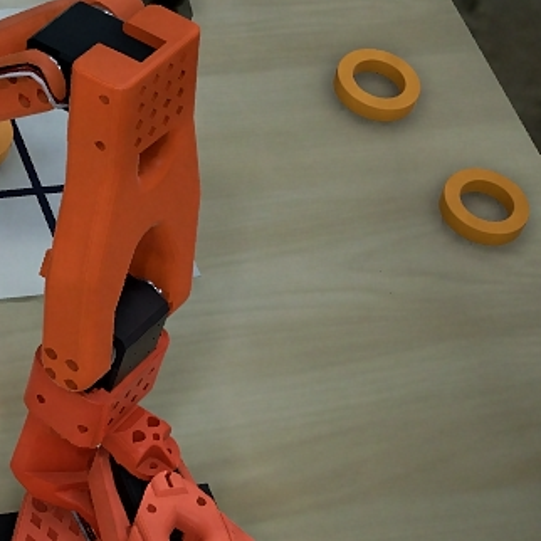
Could a parallel gripper set to 2 cm close around the orange circle at pixel 357,61? Answer yes or no. No
Estimate how far from the lens the orange circle at pixel 357,61 is. A rough figure will do. About 132 cm
